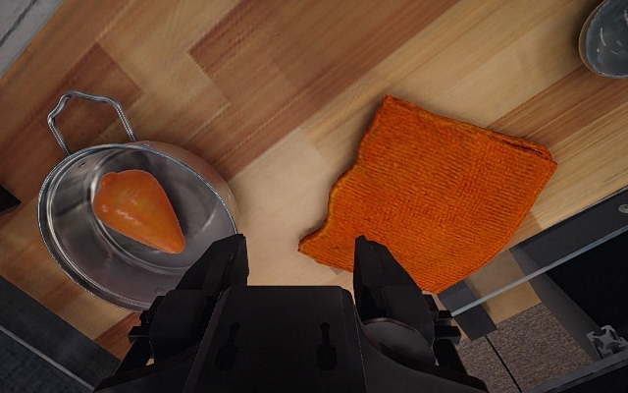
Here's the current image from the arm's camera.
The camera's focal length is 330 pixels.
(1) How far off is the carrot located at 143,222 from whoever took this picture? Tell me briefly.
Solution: That's 0.160 metres.
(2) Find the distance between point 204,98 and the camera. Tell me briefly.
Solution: Approximately 0.163 metres.
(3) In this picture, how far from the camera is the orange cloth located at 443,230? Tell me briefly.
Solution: Somewhere near 0.178 metres.
